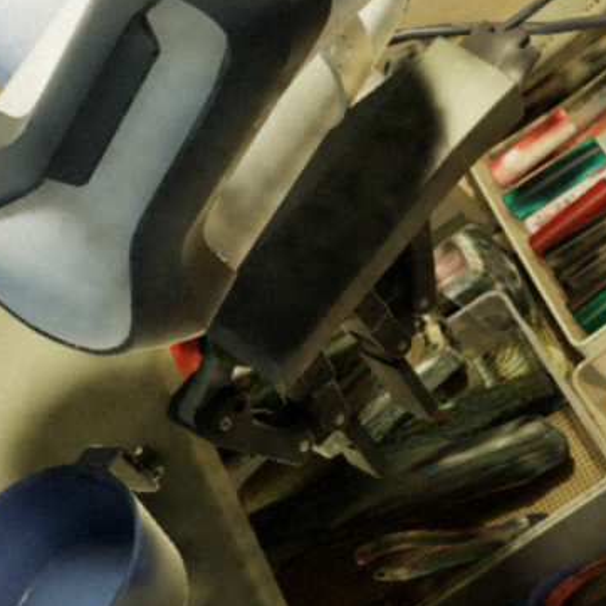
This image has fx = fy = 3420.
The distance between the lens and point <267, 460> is 1.7 metres.
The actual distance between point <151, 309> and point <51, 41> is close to 0.1 metres.
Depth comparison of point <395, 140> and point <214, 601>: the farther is point <214, 601>.
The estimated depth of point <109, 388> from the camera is 1.6 metres.
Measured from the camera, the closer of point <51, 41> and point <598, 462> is point <51, 41>.
